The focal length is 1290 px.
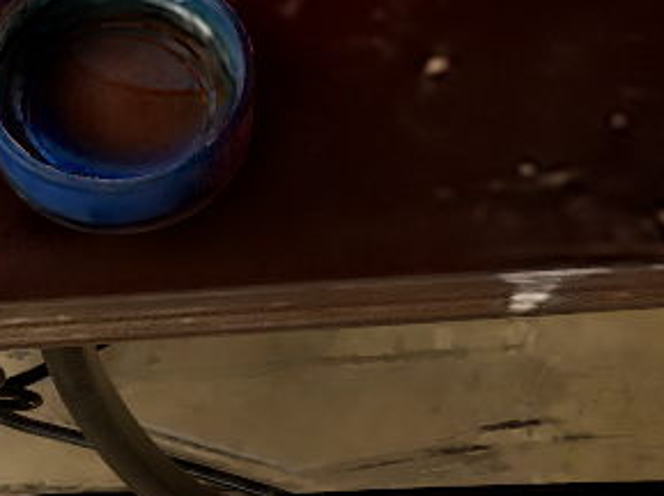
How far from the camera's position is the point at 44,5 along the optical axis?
7.99 inches

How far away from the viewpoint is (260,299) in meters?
0.20

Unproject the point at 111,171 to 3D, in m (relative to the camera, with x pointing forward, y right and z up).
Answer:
(0.199, -0.034, 0.012)

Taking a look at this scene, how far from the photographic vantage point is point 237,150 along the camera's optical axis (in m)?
0.20

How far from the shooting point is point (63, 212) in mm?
193

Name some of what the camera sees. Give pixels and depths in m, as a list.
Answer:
- blue round container [139, 47]: 0.210 m

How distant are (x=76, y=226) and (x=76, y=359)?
0.101 ft

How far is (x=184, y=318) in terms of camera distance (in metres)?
0.20

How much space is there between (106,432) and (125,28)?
3.21 inches

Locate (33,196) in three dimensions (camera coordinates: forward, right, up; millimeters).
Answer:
(193, -45, 8)

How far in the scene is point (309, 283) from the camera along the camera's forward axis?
19.8cm

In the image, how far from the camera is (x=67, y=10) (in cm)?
20.8

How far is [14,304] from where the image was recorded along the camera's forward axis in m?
0.19

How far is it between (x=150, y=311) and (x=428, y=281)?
4.3 centimetres
